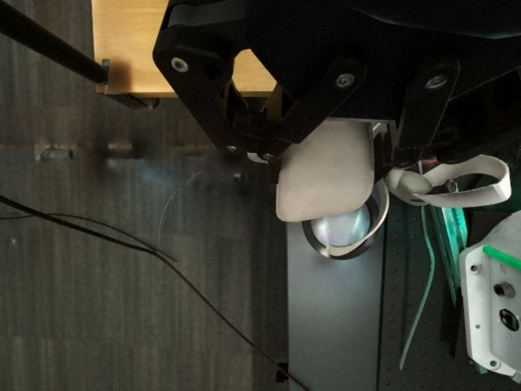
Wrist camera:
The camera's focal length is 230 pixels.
How far off is the white curved band located at 405,181 from the hand's fingertips? Use millimeters. Just the number. Answer: 188
